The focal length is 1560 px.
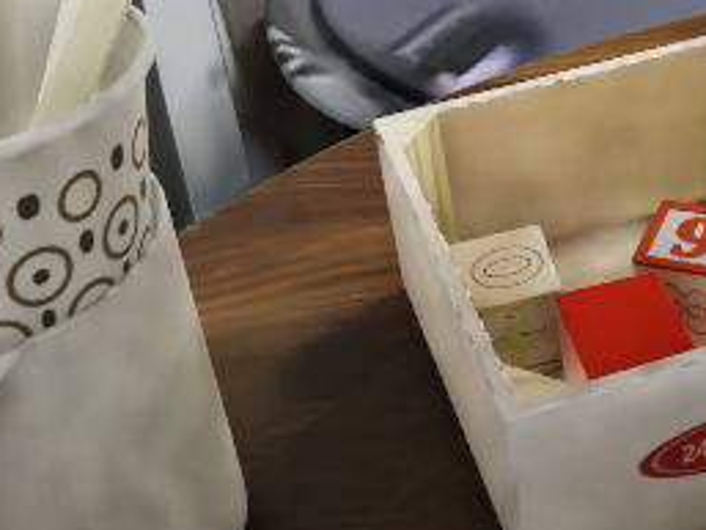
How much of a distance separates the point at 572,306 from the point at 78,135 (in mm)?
155

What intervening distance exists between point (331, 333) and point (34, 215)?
0.171 metres

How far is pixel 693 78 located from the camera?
18.06 inches

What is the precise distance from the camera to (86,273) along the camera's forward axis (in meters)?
0.332

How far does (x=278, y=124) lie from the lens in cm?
223.1

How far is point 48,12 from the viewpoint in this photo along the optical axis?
1.207ft

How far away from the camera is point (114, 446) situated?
35.3 centimetres

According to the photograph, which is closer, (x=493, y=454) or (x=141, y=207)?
(x=141, y=207)

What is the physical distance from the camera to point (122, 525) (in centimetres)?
36.5

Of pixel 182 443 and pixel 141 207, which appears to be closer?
pixel 141 207

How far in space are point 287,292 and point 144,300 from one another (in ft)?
0.491

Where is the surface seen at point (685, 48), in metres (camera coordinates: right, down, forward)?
(0.098, -0.064, 0.452)

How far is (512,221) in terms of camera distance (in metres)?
0.476

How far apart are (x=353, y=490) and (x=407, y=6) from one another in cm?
148.6

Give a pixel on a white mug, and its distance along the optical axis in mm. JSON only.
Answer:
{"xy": [67, 503], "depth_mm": 355}

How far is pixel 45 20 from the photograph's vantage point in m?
0.369

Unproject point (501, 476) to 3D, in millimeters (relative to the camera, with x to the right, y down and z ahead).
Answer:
(36, 50, 376)
